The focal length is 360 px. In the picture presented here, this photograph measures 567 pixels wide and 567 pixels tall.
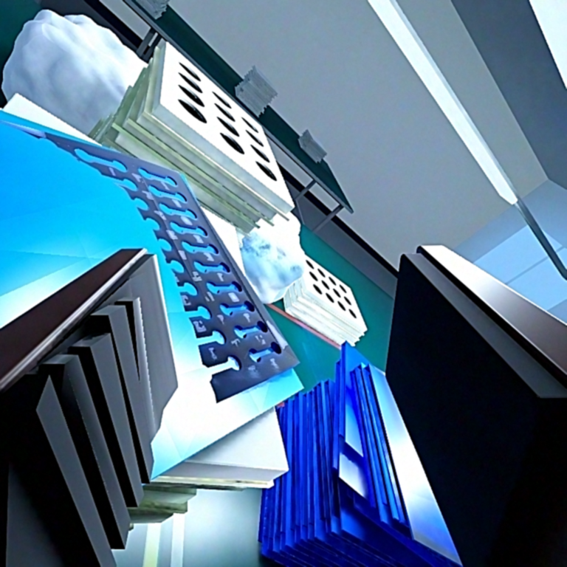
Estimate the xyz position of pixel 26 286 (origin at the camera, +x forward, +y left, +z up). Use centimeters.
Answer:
(17.5, 12.4, -0.1)

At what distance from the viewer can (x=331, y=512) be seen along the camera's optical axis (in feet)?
1.66

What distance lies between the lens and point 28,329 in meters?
0.04

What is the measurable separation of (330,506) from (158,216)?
1.511 ft

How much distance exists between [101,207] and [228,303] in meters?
0.12

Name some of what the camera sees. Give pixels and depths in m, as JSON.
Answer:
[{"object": "white tray", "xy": [175, 95], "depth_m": 0.479}]

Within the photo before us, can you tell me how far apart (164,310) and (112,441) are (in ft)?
0.08

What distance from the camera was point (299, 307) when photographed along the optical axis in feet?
3.90

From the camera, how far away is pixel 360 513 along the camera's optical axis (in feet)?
1.73

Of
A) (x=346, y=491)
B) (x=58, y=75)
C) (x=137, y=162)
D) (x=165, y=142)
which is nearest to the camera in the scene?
(x=137, y=162)

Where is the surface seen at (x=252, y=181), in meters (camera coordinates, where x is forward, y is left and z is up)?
(0.515, 0.044, 0.145)

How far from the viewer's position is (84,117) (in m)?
0.80

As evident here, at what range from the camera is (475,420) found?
37 millimetres

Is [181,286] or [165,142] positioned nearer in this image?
[181,286]

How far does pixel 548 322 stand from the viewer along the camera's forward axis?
37mm

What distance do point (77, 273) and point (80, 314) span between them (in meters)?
0.19

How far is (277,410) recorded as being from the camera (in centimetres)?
77.9

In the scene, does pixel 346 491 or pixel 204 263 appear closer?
pixel 204 263
